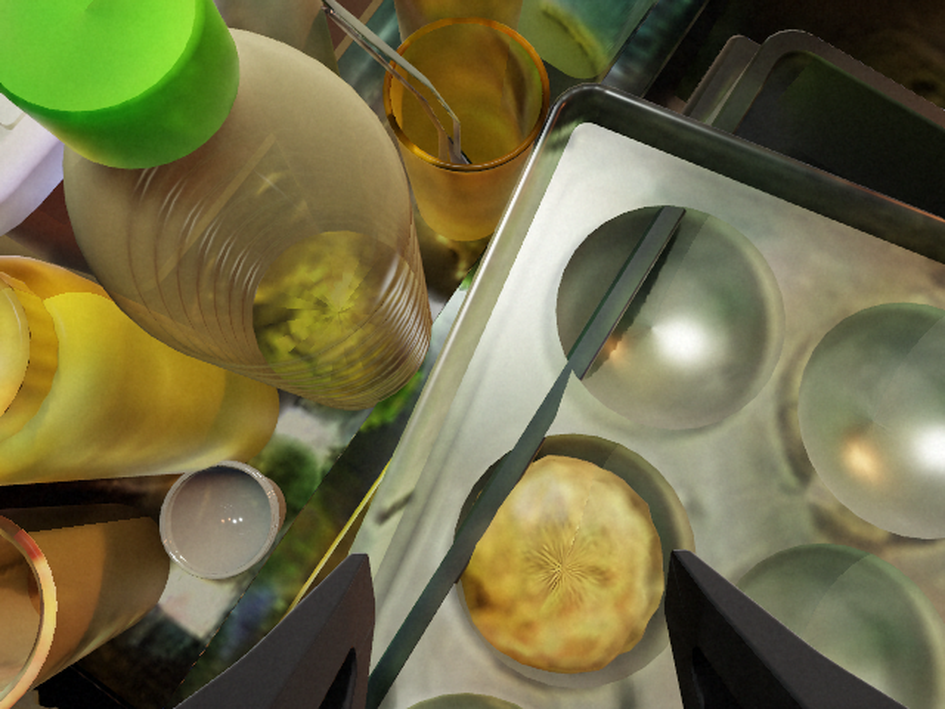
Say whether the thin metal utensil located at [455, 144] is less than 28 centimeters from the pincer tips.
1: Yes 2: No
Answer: 1
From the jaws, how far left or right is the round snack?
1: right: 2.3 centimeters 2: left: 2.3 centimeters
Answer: 1
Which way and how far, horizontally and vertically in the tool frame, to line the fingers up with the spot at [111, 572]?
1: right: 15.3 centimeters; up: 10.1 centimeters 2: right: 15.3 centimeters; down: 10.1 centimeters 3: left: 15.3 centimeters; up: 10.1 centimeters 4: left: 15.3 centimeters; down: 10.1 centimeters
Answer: 4
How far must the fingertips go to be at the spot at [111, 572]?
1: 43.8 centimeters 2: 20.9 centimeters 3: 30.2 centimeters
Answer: 2
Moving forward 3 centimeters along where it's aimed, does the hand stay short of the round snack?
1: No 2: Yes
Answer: 2
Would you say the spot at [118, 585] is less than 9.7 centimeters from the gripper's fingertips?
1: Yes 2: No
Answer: 2
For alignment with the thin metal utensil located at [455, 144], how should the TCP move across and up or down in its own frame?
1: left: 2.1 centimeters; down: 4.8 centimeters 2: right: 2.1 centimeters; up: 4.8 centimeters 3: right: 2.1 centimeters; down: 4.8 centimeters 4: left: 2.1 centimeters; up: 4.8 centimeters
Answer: 4
